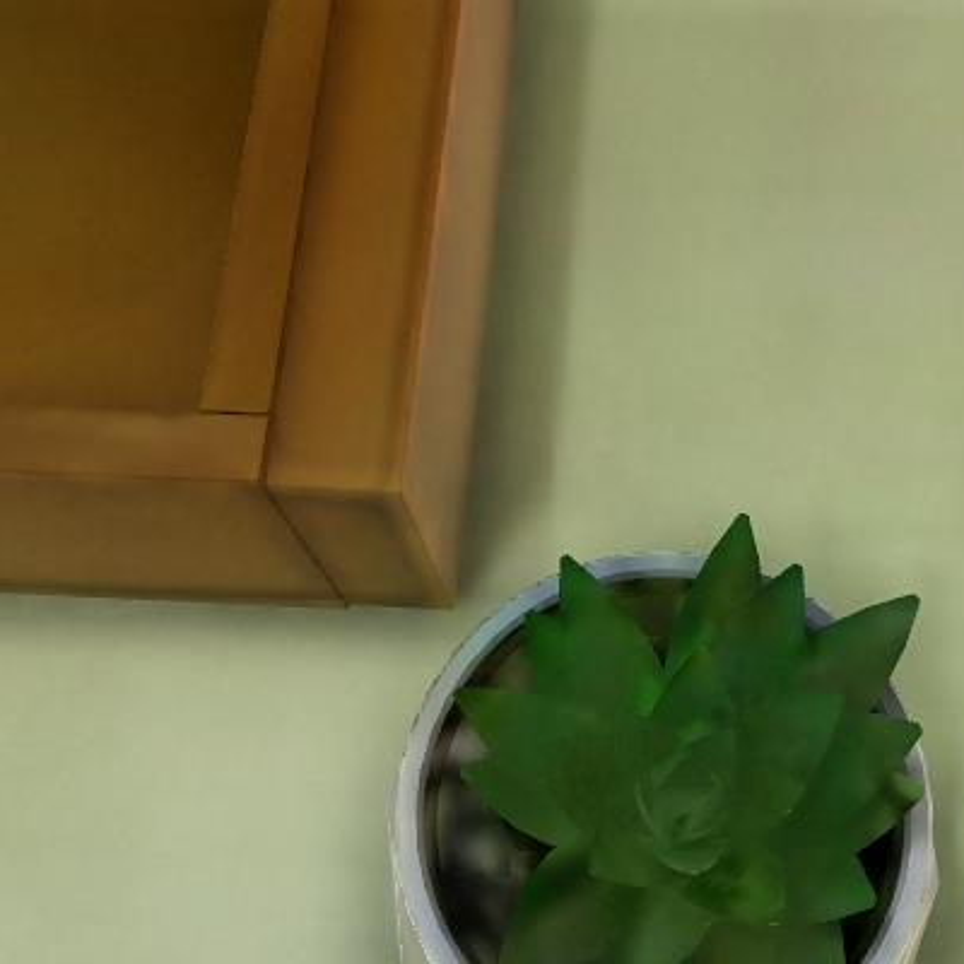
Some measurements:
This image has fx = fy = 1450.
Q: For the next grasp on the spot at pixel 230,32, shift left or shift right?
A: left
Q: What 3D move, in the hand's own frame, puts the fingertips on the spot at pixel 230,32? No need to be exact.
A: 7 cm to the left; 5 cm up; 16 cm forward
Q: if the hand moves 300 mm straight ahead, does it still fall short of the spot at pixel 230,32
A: no
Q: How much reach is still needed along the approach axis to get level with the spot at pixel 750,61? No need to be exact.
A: 16 cm
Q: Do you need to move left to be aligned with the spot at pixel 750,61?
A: no
